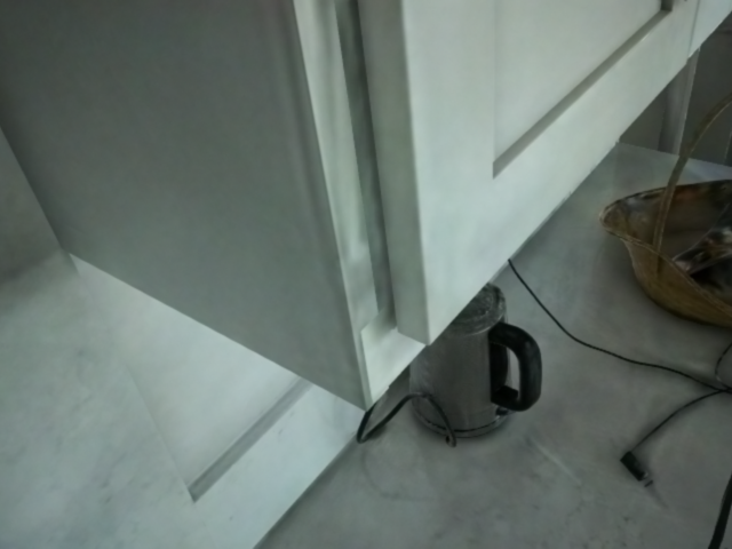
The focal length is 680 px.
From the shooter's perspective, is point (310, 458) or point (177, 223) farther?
point (310, 458)

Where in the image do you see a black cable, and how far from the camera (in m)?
(638, 469), 0.832 m

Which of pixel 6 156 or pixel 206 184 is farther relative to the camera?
pixel 6 156

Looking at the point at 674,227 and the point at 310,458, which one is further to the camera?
the point at 674,227

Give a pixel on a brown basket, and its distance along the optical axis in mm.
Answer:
(721, 287), 1060 mm

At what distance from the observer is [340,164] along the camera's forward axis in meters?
0.257

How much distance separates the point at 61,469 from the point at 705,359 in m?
0.836

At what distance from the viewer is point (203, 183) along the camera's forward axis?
31.0 centimetres

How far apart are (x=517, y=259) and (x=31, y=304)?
85.9 centimetres

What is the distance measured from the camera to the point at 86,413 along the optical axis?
553 mm

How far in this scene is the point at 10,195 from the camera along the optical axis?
445 millimetres

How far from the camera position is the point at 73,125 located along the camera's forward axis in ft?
1.178

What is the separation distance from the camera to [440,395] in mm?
863

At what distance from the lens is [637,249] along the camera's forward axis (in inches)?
40.93

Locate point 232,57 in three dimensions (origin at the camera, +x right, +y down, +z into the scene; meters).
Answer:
(-0.048, -0.079, 0.246)

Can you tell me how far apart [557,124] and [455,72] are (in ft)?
0.381

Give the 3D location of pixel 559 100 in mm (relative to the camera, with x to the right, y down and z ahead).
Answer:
(105, -94, 366)

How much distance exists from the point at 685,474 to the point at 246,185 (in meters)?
0.750

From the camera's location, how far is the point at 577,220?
1.243m
